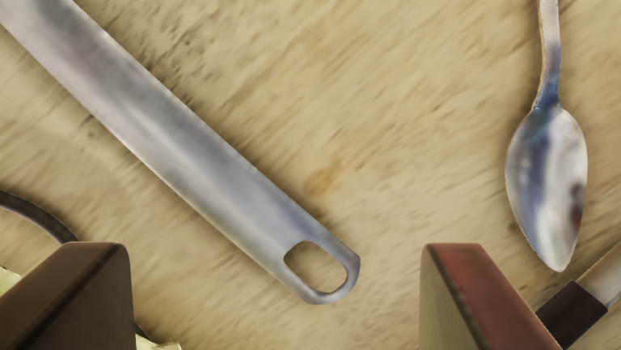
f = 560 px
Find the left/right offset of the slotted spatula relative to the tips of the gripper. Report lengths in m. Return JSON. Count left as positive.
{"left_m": 0.040}
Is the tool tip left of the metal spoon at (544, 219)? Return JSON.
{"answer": true}
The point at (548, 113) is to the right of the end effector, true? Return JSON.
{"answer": true}
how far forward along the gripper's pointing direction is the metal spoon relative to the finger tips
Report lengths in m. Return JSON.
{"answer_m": 0.104}
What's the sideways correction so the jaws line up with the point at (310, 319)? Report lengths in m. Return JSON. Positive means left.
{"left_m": -0.005}
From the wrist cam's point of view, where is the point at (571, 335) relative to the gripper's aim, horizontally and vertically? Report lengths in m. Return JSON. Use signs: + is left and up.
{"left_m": -0.082, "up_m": -0.050}
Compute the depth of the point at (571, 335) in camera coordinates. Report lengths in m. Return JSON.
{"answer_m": 0.166}
